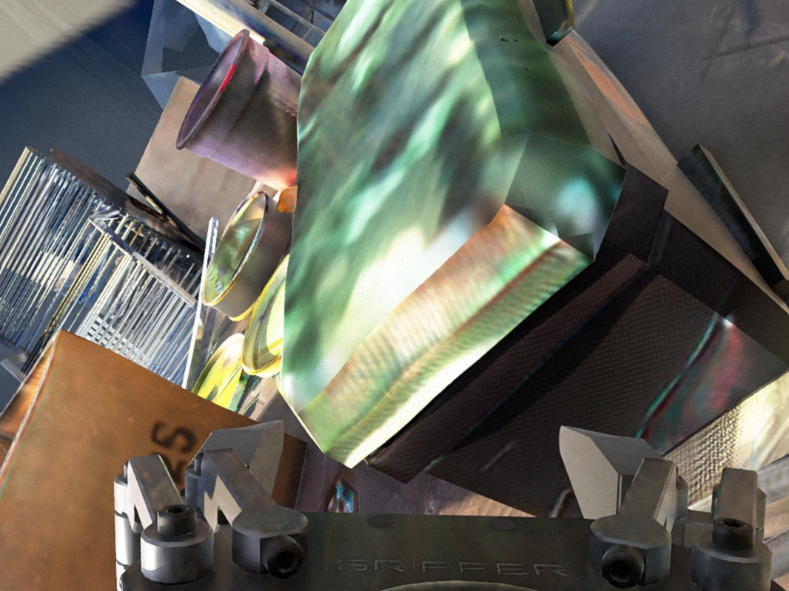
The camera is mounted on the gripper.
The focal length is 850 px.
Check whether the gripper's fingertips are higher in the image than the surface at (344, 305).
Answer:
No.
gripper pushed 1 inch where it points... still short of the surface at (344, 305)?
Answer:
Yes.
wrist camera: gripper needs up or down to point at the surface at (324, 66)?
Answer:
Go up to aim at the surface at (324, 66).
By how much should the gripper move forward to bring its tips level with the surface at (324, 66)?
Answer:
10.2 inches in the pointing direction.
